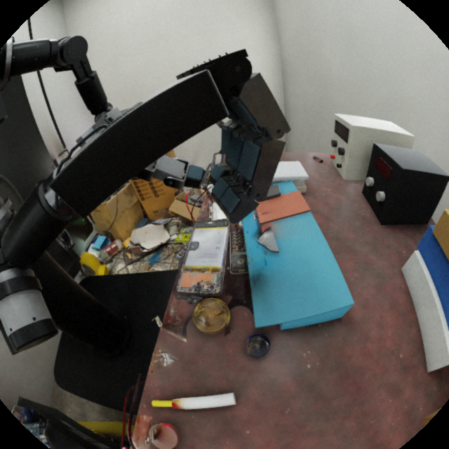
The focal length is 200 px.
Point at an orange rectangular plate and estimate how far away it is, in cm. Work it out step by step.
Position in the image: (297, 202)
Edges: (256, 213), (305, 200)
Apparent span = sqrt((305 - 256)^2 + (213 - 200)^2) = 51 px
True span: about 9.5 cm
Distance = focal length * true span / apparent span = 200 * 9.5 / 51 = 37.3 cm
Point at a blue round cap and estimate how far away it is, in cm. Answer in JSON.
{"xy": [262, 346], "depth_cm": 20.9}
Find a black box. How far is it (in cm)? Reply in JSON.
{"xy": [388, 188], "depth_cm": 28.3}
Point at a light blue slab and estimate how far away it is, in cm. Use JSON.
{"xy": [291, 277], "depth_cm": 24.6}
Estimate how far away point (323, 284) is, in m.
0.220
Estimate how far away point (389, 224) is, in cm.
31.3
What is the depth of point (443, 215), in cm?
14.3
